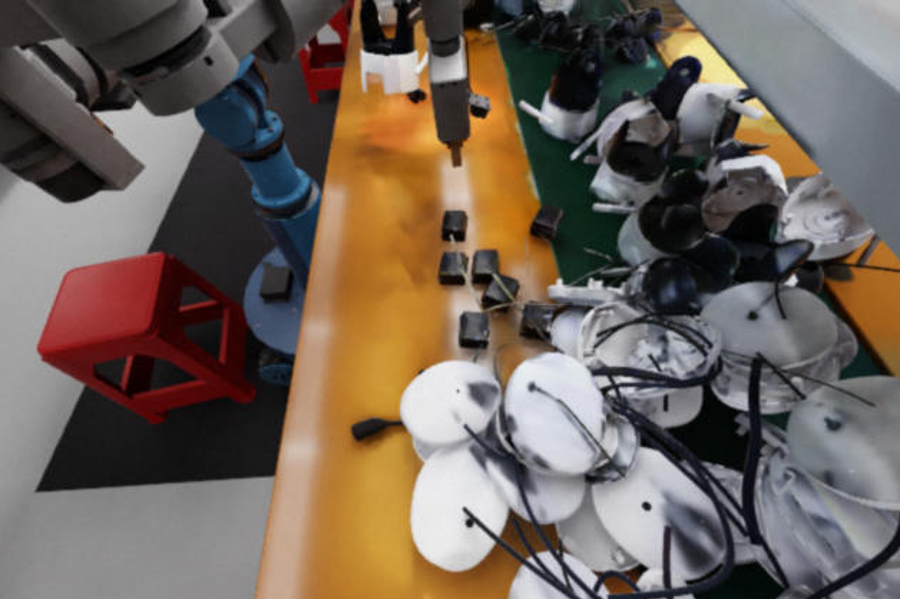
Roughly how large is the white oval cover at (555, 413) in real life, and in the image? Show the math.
True size ≈ 12.8 cm
Opposite edges: (555, 352), (555, 472)
Apparent size = 472 - 352 = 120 px
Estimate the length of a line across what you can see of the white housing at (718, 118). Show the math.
True size ≈ 10.6 cm
Opposite edges: (718, 83), (718, 144)
Apparent size = 144 - 83 = 61 px
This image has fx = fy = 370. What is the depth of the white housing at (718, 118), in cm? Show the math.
Depth = focal length · true size / apparent size = 370 · 10.6 / 61 = 64.3 cm
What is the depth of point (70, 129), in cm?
32.5
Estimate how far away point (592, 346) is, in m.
0.488
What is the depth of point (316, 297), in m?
0.619
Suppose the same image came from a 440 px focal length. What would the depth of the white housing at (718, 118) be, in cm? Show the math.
Depth = focal length · true size / apparent size = 440 · 10.6 / 61 = 76.5 cm
